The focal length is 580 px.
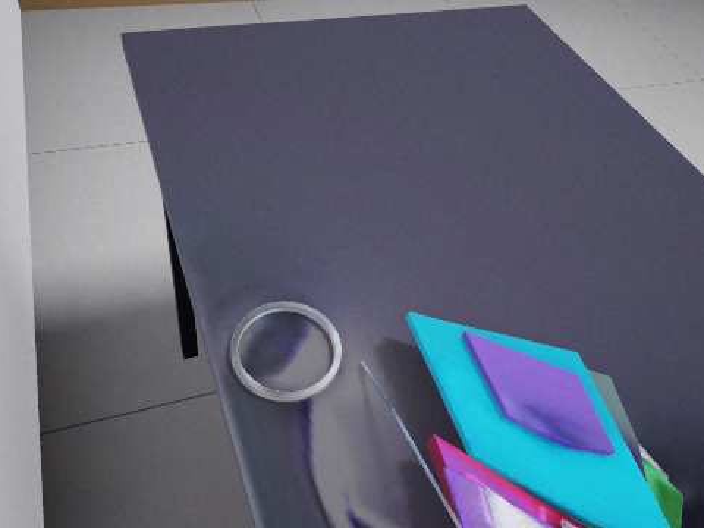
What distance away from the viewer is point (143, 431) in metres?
1.104

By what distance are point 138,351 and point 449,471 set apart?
0.977 metres

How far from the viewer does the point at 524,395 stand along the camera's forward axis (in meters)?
0.412

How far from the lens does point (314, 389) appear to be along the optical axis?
0.433 metres

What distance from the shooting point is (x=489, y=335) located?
1.470 ft

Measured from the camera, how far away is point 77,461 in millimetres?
1050

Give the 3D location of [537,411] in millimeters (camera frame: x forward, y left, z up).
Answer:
(405, -127, -101)

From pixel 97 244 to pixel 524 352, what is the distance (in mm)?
1182

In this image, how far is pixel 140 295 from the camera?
50.89 inches

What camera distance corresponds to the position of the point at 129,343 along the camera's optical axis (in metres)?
1.214

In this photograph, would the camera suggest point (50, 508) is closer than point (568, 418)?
No

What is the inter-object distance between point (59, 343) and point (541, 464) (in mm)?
1084

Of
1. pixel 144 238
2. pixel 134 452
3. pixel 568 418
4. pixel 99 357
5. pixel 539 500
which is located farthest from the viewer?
pixel 144 238

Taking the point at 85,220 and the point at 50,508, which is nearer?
the point at 50,508

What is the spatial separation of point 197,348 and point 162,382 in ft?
0.316

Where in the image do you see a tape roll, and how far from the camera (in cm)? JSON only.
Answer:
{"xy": [323, 383], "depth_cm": 43.7}

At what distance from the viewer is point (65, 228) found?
4.515 ft

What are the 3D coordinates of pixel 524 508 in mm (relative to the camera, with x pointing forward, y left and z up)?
(373, -108, -154)
